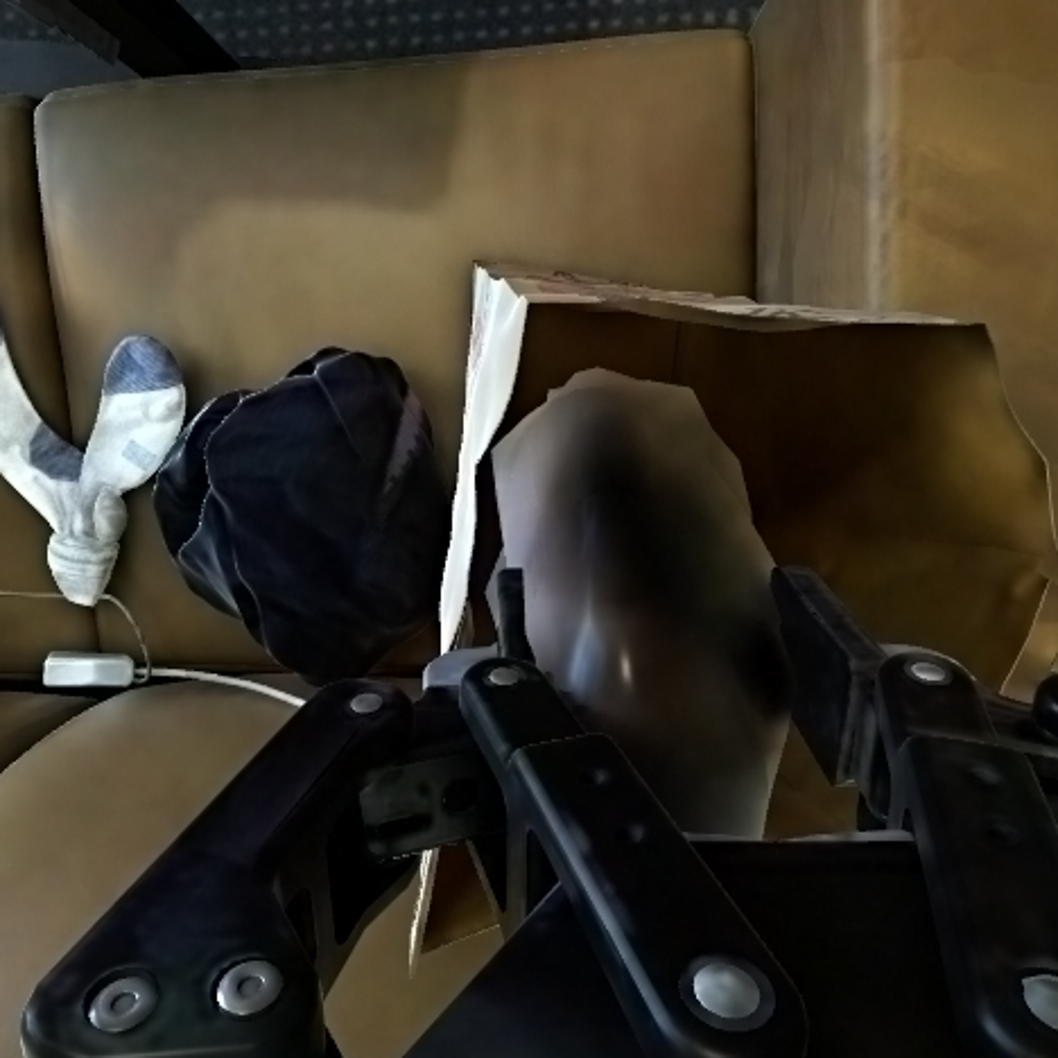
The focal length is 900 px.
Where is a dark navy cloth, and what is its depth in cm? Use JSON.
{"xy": [356, 518], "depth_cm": 62.8}
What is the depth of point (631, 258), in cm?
68.2
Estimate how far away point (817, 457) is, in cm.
49.5
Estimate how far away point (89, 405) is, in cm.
78.0
